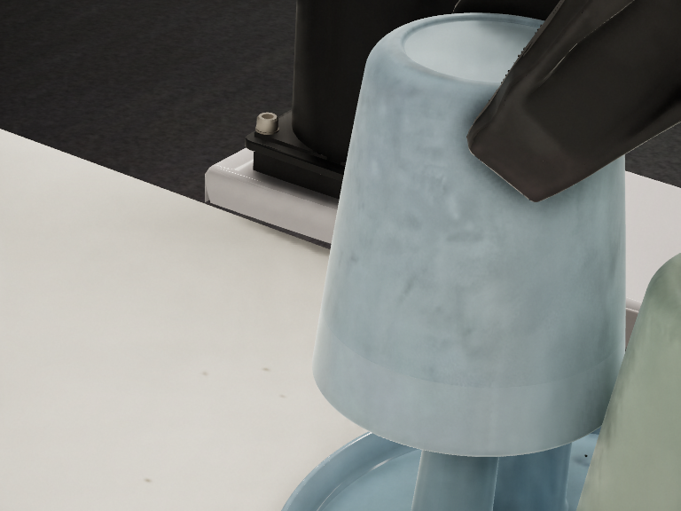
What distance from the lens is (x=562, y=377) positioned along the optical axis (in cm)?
37.7

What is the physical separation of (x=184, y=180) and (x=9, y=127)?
29.7 centimetres

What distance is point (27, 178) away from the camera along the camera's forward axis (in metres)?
0.680

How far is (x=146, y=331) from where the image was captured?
0.586m

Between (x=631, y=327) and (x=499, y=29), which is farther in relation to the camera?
(x=631, y=327)

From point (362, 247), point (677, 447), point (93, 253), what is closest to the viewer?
point (677, 447)

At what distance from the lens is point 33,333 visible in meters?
0.581

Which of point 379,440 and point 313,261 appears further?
point 313,261

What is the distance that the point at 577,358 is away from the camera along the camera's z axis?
378 millimetres

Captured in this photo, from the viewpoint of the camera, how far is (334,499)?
50.5cm

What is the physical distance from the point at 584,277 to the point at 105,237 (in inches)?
12.03

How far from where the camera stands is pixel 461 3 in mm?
398

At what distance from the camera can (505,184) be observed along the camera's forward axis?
35.7 cm

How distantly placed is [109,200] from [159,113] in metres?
1.872

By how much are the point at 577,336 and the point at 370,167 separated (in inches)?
2.32

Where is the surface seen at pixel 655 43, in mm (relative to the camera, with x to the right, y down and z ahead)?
(61, -41, 333)

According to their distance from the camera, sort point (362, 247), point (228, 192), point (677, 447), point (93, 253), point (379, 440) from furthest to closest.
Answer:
point (228, 192) > point (93, 253) > point (379, 440) > point (362, 247) > point (677, 447)

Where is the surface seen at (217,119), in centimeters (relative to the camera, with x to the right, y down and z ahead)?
(-18.1, -20.0, 251.7)

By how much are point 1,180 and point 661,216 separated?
0.914 feet

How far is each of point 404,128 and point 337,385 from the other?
0.217 feet

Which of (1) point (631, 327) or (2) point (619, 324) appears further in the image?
(1) point (631, 327)

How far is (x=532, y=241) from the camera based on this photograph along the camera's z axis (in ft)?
1.187

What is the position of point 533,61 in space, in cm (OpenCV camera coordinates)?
(3.8, -3.8, 33.4)
